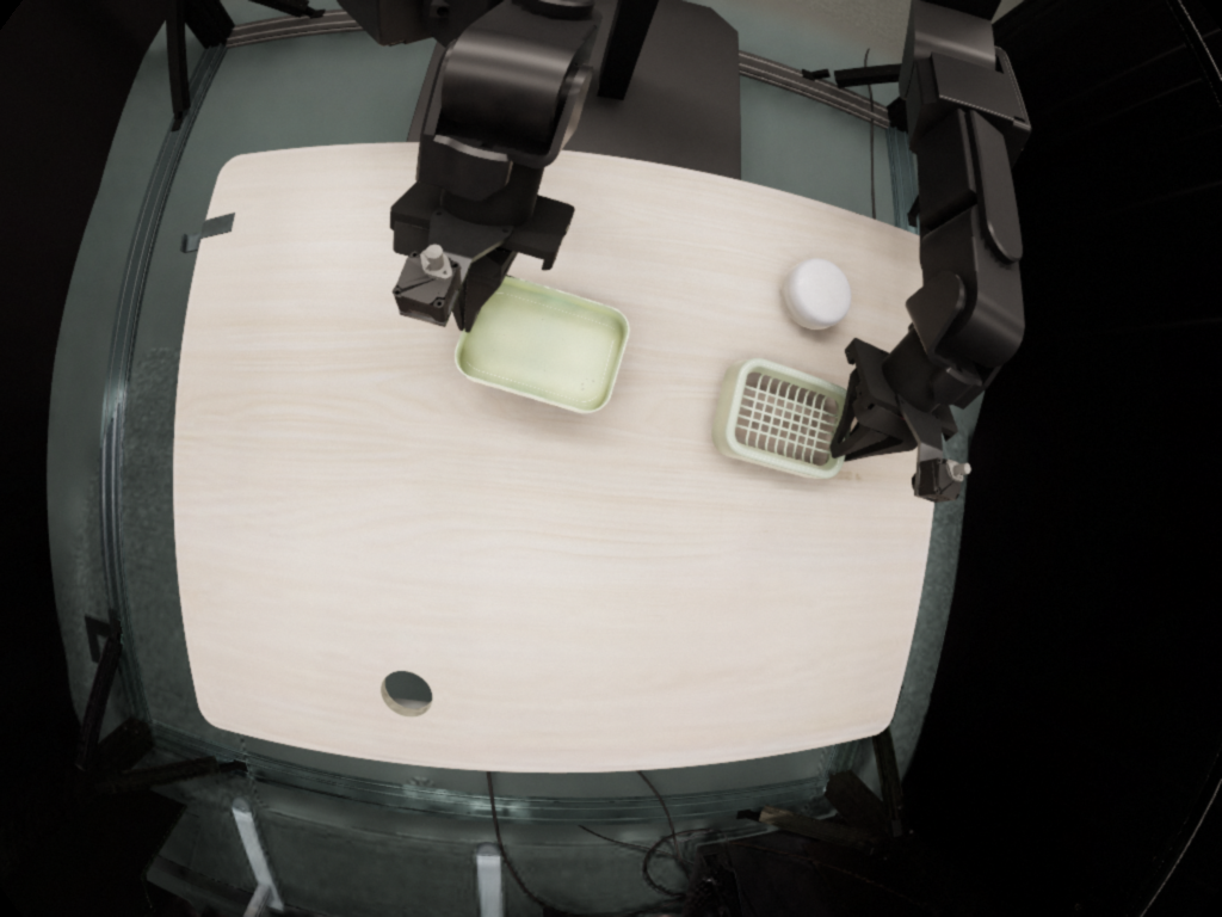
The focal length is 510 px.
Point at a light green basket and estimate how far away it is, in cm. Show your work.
Pixel: (727, 414)
Opposite edges: (770, 468), (797, 370)
Apparent size = √((797 - 770)² + (468 - 370)²) = 102 px
True size ≈ 8.8 cm
Depth = focal length · true size / apparent size = 510 · 8.8 / 102 = 44.0 cm
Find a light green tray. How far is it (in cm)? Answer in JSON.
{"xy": [556, 352], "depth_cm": 39.1}
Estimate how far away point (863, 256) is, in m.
0.471
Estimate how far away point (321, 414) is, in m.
0.394
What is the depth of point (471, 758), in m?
0.428
